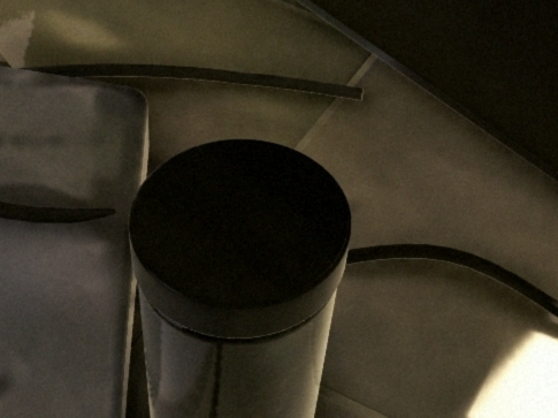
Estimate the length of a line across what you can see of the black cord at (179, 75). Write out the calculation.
Physical size ≈ 11.2 cm
Edges: (48, 65), (363, 90)
Size in the image = sqrt((363 - 48)^2 + (90 - 65)^2) = 316 px
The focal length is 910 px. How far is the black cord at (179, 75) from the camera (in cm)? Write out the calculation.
Depth = focal length * physical size / size in the image = 910 * 11.2 / 316 = 32.3 cm
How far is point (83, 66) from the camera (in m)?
0.32
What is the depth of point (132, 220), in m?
0.18
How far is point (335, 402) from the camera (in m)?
0.26
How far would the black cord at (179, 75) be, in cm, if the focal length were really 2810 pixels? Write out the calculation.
Depth = focal length * physical size / size in the image = 2810 * 11.2 / 316 = 99.6 cm
